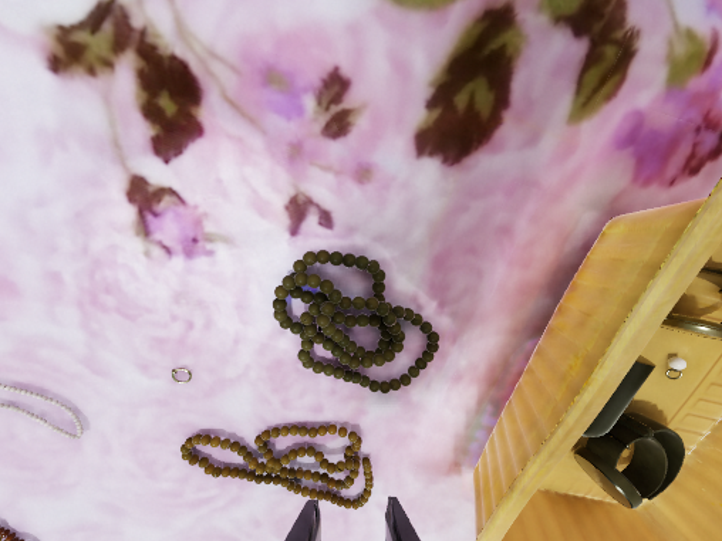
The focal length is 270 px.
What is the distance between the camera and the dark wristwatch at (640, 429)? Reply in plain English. From the viewpoint of this photo, the dark wristwatch at (640, 429) is 17.8 centimetres away.
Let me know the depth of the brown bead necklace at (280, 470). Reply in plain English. From where the picture was taken, the brown bead necklace at (280, 470) is about 20.0 centimetres away.
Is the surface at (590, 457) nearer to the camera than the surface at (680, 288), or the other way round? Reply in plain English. Of the surface at (590, 457) and the surface at (680, 288), the one nearer the lens is the surface at (680, 288).
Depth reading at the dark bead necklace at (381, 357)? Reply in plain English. In this image, the depth of the dark bead necklace at (381, 357) is roughly 17.4 centimetres.
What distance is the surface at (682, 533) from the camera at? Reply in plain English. Measured from the camera, the surface at (682, 533) is 20.3 centimetres away.
